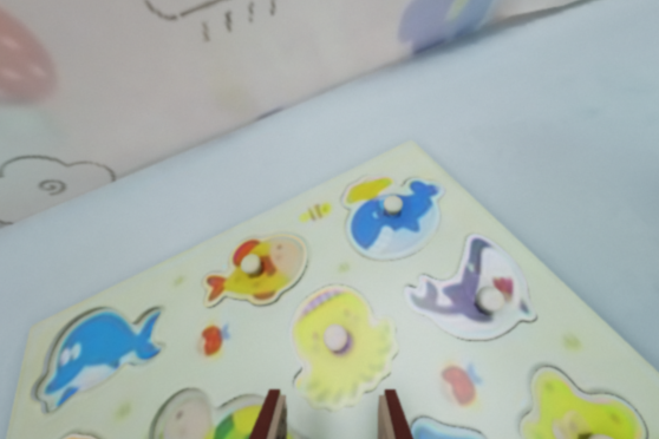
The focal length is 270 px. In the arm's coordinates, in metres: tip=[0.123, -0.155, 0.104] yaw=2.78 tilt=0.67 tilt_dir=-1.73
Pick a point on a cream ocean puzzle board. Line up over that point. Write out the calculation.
Cream ocean puzzle board: at (98, 359)
Where the gripper would land: (350, 414)
Gap right in the picture ≈ -0.151 m
Gap up in the picture ≈ 0.023 m
Picture right, in the arm's axes = (cos(yaw), sin(yaw)) = (cos(2.78), sin(2.78)) = (-0.935, 0.354)
Picture up, in the arm's axes = (-sin(yaw), cos(yaw)) = (-0.354, -0.935)
Move = gap right × picture right + gap up × picture up = -0.151 × (-0.935, 0.354) + 0.023 × (-0.354, -0.935) = (0.133, -0.075) m
New position = tip + move = (0.123, -0.155) + (0.133, -0.075) = (0.256, -0.230) m
Length of the move = √(0.133² + (-0.075)²) = 0.153 m
Lined up before moving (within 0.02 m)? 0.153 ≥ 0.02, so no
